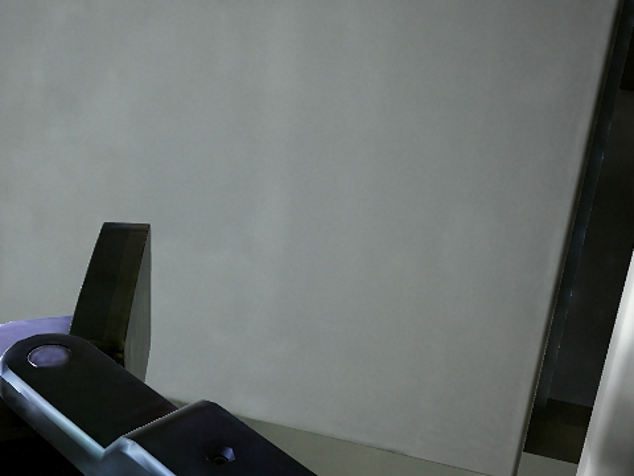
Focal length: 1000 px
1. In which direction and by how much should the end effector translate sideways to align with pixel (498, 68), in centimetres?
right by 4.1 centimetres
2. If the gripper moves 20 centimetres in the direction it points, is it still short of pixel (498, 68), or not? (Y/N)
N
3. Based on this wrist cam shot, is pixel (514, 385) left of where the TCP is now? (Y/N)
N
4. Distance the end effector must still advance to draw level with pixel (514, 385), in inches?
4.0 inches
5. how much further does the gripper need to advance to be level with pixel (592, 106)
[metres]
0.099 metres
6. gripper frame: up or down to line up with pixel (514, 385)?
down
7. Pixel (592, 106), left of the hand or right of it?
right
